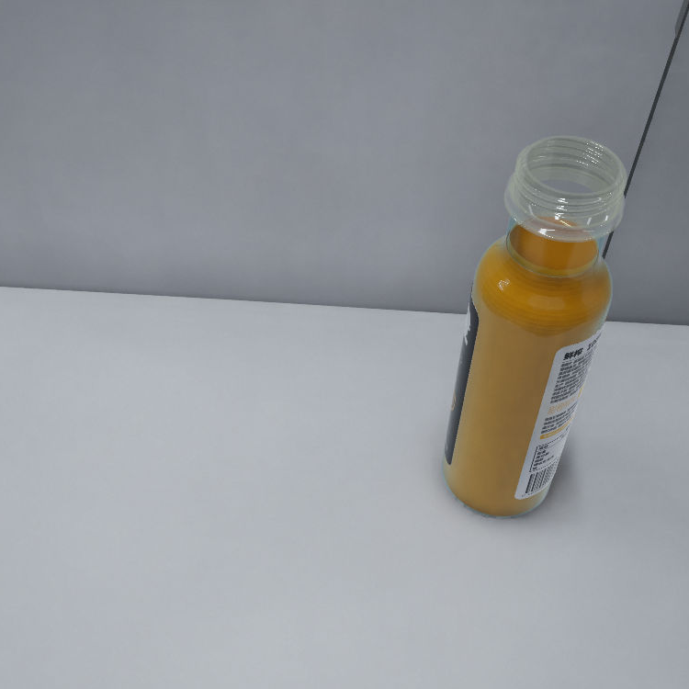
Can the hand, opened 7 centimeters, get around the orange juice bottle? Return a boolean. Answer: true
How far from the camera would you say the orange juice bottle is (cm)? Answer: 37.1
